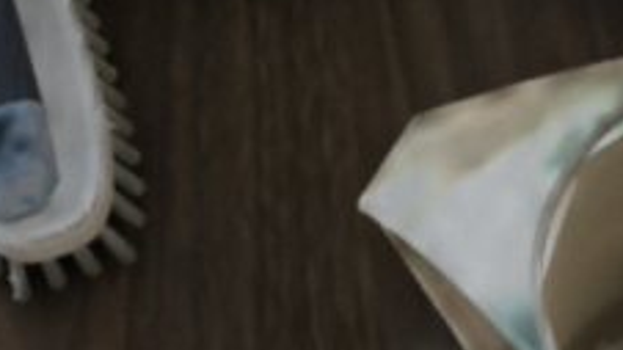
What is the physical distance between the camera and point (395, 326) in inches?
14.23

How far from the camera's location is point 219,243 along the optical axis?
1.228ft

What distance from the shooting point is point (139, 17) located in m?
0.403

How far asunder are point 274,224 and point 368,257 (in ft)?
0.074

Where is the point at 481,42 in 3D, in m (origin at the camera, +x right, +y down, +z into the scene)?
(0.040, -0.031, 0.390)

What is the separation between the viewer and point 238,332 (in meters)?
0.365

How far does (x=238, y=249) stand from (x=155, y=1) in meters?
0.070

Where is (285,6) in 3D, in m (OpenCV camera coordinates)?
(-0.006, -0.040, 0.400)

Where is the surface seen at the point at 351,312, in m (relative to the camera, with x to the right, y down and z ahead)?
(0.009, 0.030, 0.364)

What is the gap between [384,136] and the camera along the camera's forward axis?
0.382 metres

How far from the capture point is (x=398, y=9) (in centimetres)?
39.6

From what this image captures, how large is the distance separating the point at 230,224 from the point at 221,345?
0.029m

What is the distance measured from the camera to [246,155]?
38.3cm

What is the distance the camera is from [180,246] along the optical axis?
375mm

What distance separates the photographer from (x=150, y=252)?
1.231ft
